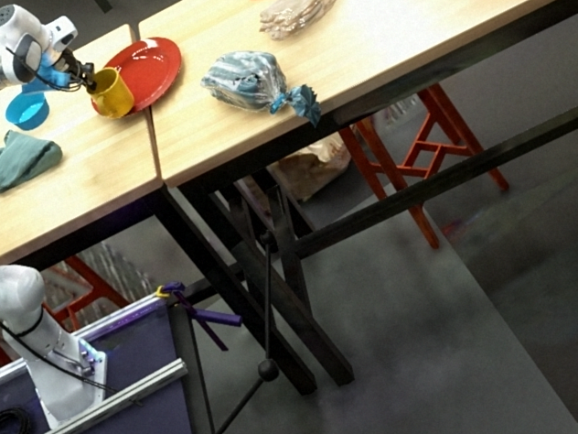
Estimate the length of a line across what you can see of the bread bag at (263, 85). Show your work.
Actual size ≈ 14.1 cm
Endpoints: (257, 112), (271, 54)
Size in pixels = sqrt((271 - 257)^2 + (112 - 54)^2) = 60 px
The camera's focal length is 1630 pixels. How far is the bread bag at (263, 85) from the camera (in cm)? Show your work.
Distance = focal length * actual size / size in pixels = 1630 * 14.1 / 60 = 383.1 cm
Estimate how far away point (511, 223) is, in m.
4.449
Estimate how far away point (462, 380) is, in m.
4.185
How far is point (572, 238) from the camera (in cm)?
431.5
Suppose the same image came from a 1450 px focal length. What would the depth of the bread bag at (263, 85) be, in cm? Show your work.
Distance = focal length * actual size / size in pixels = 1450 * 14.1 / 60 = 340.8 cm
